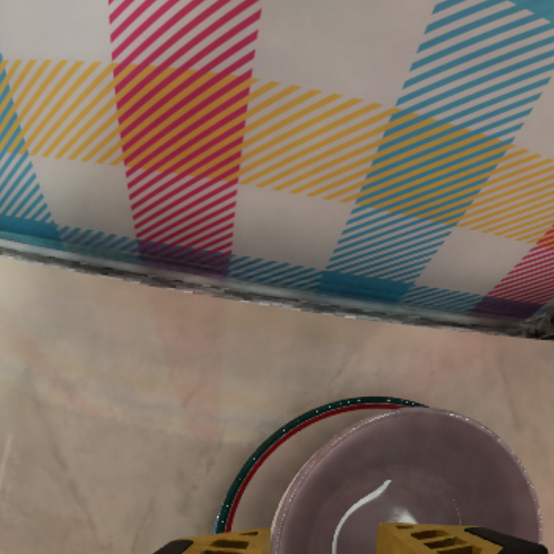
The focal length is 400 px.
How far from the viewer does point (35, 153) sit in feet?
0.886

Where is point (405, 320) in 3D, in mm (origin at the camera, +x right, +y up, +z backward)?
(132, -45, -397)

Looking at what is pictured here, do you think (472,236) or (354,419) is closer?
(354,419)

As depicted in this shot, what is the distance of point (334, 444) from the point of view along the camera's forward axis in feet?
0.598

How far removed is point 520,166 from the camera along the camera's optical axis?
0.788ft

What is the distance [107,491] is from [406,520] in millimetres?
192

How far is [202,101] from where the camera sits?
229 mm

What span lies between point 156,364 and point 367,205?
0.193 m

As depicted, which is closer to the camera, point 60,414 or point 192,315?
point 60,414

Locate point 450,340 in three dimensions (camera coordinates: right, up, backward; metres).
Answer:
(0.150, -0.056, -0.322)

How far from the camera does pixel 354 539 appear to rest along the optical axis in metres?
0.207

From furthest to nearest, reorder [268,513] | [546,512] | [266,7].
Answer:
[546,512]
[268,513]
[266,7]

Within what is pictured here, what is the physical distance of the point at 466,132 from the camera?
8.91 inches

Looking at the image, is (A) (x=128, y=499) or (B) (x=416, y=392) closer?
(A) (x=128, y=499)

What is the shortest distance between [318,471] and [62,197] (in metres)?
0.294

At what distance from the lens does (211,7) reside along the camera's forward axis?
0.177 m

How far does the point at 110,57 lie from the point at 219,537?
0.248 metres

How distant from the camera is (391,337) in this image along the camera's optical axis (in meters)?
0.316

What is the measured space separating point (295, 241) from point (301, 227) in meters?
0.019

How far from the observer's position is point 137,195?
11.94 inches

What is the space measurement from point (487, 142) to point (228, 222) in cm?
20.5

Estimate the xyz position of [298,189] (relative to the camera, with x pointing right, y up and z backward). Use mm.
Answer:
(15, 63, -285)

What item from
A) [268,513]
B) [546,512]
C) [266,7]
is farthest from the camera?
[546,512]
